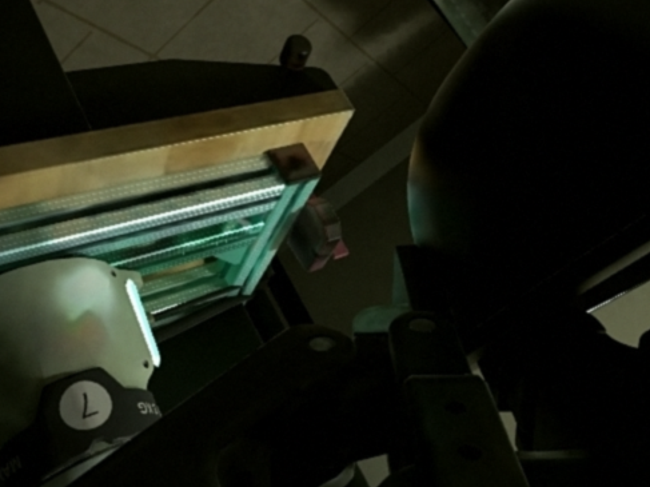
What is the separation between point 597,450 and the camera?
3.94 inches

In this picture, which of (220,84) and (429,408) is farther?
(220,84)

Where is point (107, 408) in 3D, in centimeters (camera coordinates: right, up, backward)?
(-14.8, -11.2, -48.6)

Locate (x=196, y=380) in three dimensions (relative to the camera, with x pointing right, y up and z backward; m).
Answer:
(-0.132, -0.141, -0.737)

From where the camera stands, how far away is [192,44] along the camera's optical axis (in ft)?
5.120

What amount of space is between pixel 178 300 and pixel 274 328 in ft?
0.418

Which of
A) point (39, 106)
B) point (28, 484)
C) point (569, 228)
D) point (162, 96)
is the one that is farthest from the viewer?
point (162, 96)

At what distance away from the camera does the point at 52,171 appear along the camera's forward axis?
50.3cm

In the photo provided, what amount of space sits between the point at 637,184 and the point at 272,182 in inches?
20.42

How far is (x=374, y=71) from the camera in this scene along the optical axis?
6.683 ft

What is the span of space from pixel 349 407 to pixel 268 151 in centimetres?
52.2

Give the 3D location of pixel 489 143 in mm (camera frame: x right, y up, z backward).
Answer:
(29, 18, -126)

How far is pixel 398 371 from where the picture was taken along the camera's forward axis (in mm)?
113

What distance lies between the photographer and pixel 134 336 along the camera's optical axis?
55.3 centimetres

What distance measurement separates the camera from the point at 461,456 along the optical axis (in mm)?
87

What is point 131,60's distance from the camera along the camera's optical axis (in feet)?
4.946

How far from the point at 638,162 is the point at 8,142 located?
0.493 metres

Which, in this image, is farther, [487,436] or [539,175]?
[539,175]

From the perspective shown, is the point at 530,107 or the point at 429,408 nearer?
the point at 429,408

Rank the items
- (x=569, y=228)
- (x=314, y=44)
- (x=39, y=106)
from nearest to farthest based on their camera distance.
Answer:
(x=569, y=228), (x=39, y=106), (x=314, y=44)

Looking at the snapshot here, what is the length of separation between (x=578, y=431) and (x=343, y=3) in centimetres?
170.9

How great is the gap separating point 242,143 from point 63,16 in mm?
901

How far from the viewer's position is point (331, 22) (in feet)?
5.709
